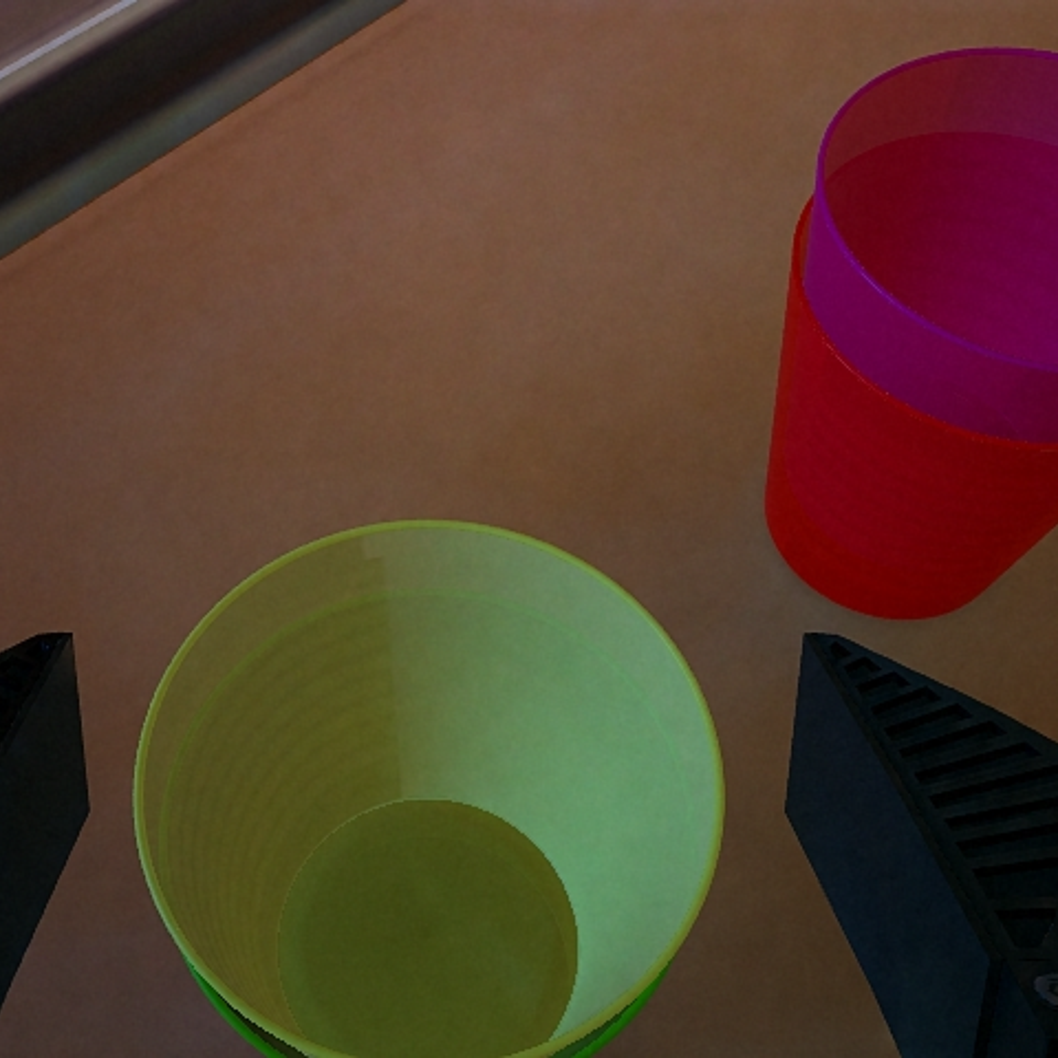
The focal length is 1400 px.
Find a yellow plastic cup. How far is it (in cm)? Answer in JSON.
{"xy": [316, 807], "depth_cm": 25.2}
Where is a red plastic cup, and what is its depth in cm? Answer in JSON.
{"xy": [889, 492], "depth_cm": 26.2}
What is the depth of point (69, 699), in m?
0.182
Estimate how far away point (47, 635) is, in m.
0.182
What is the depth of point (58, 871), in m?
0.177
